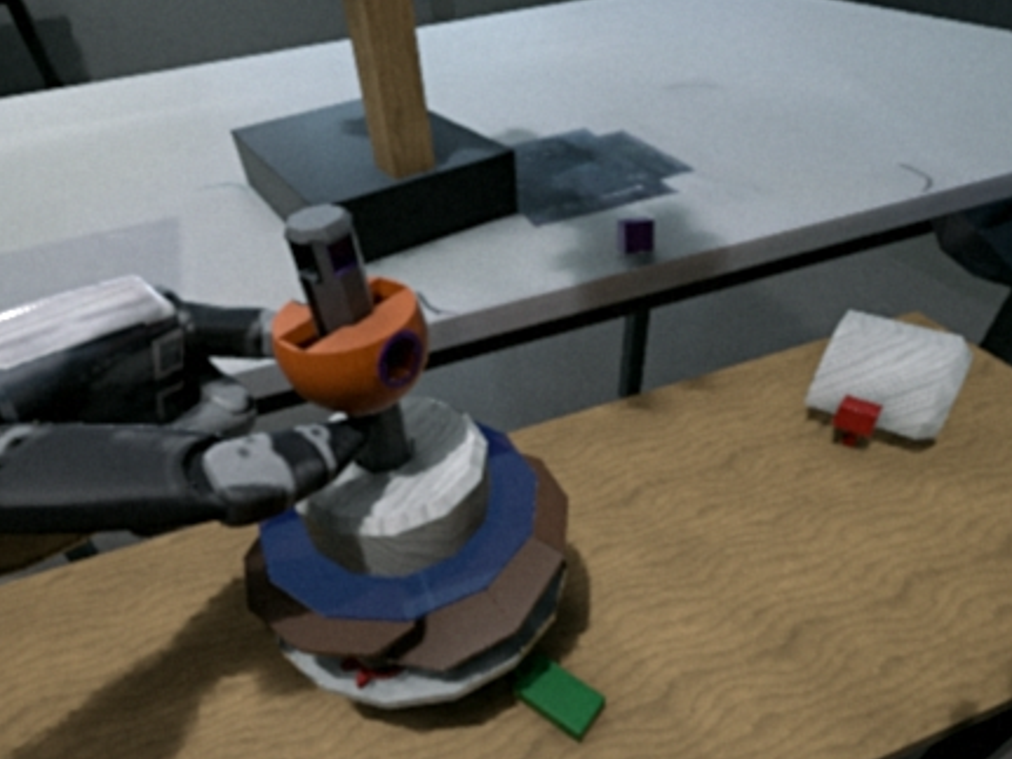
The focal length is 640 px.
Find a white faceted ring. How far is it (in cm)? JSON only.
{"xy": [405, 532], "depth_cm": 21.1}
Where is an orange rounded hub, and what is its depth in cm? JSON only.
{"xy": [351, 367], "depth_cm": 17.9}
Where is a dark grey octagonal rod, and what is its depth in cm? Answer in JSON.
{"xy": [332, 276], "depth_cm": 17.5}
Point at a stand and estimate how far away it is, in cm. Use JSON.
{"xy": [435, 172], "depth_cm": 37.0}
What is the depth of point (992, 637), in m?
0.277
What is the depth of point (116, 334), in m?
0.186
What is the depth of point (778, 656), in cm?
27.9
